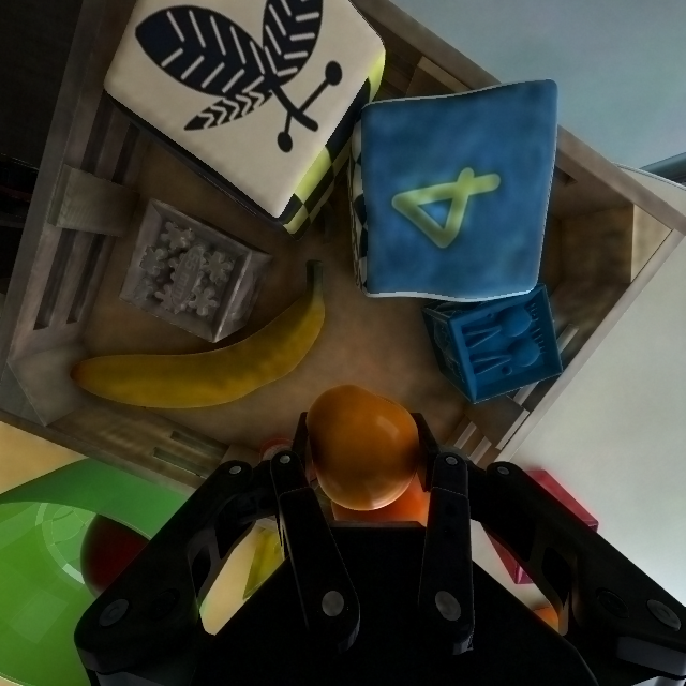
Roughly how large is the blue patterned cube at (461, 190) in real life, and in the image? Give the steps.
Real span ~ 8.2 cm
Opposite edges: (348, 190), (549, 190)
Span in pixels = 549 - 348 = 201 px
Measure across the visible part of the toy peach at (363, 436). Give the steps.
Real span ~ 5.6 cm
Opposite edges: (354, 385), (376, 509)
Span in pixels = sqrt((376 - 354)**2 + (509 - 385)**2) = 126 px
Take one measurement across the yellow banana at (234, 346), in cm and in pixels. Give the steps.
Real span ~ 14.9 cm
Opposite edges: (113, 400), (324, 306)
Span in pixels = sqrt((324 - 113)**2 + (400 - 306)**2) = 231 px
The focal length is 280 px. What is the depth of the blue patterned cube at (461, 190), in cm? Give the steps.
Depth = focal length * real span / span in pixels = 280 * 8.2 / 201 = 11.4 cm
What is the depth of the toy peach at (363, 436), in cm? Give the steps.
Depth = focal length * real span / span in pixels = 280 * 5.6 / 126 = 12.4 cm
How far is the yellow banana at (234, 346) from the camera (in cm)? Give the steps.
Depth = focal length * real span / span in pixels = 280 * 14.9 / 231 = 18.1 cm
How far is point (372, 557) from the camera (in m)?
0.08
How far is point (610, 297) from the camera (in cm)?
16.2
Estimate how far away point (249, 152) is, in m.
0.11
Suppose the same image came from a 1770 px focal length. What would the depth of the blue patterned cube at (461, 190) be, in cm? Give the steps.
Depth = focal length * real span / span in pixels = 1770 * 8.2 / 201 = 72.2 cm
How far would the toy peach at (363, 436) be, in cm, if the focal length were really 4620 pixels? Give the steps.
Depth = focal length * real span / span in pixels = 4620 * 5.6 / 126 = 205.3 cm
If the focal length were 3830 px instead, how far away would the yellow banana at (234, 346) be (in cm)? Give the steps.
Depth = focal length * real span / span in pixels = 3830 * 14.9 / 231 = 247.0 cm
